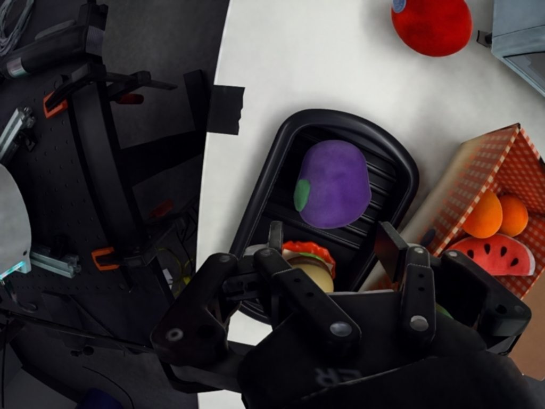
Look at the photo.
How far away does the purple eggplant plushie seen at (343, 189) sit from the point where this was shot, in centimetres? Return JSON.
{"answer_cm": 20.9}
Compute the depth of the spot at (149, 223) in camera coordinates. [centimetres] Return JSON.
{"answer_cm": 35.7}
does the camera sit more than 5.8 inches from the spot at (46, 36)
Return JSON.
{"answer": true}
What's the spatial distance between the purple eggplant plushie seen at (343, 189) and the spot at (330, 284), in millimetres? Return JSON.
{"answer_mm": 100}
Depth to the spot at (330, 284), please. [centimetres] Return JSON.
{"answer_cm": 25.1}
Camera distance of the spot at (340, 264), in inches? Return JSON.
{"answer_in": 12.0}
